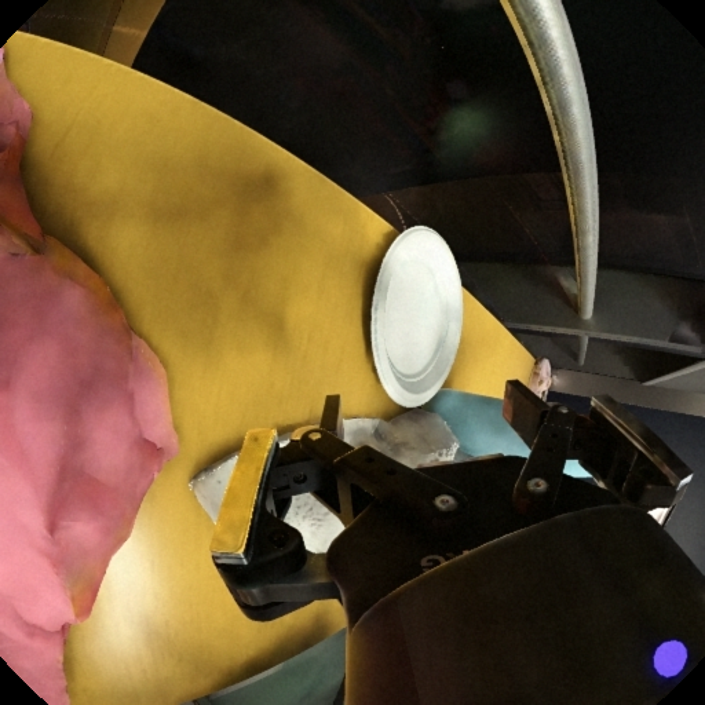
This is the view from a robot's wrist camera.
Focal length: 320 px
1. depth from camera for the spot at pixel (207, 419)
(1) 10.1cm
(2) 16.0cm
2
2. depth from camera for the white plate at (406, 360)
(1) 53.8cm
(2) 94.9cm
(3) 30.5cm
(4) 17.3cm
3
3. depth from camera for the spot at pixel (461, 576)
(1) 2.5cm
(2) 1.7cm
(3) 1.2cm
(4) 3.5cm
4
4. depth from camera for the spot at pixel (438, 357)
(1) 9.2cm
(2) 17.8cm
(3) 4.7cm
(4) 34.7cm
4
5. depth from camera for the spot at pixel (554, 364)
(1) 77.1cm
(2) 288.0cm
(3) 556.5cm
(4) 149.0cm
4
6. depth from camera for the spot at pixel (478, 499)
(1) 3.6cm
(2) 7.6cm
2
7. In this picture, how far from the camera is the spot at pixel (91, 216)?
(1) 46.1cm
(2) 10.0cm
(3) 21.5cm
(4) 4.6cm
2
